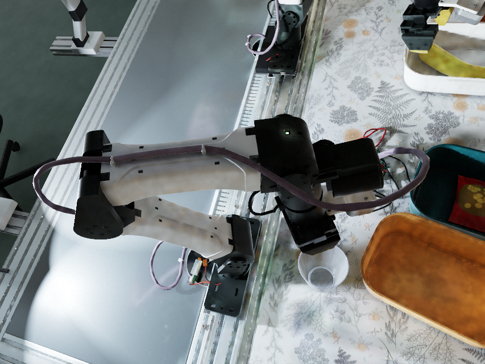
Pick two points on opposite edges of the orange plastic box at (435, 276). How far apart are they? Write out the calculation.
Actual span: about 16.6 cm
Endpoints: (416, 317), (457, 230)
Span in pixels = sqrt((457 - 416)^2 + (317 - 230)^2) = 96 px
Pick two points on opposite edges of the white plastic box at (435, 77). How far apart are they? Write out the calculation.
Actual span: about 16.0 cm
Endpoints: (404, 64), (474, 94)
Span in pixels = sqrt((474 - 404)^2 + (94 - 64)^2) = 76 px
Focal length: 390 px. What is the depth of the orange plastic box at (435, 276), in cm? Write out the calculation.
Distance = focal length * actual span / span in pixels = 390 * 16.6 / 96 = 67.4 cm
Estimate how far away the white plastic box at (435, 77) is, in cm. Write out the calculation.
Distance = focal length * actual span / span in pixels = 390 * 16.0 / 76 = 82.1 cm
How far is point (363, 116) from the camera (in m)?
0.890
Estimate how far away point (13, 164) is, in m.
2.202
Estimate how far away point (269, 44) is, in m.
1.046
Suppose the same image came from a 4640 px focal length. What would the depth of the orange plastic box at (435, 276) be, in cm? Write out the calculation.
Distance = focal length * actual span / span in pixels = 4640 * 16.6 / 96 = 802.3 cm
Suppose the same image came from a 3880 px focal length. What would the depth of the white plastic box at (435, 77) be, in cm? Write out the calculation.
Distance = focal length * actual span / span in pixels = 3880 * 16.0 / 76 = 816.8 cm
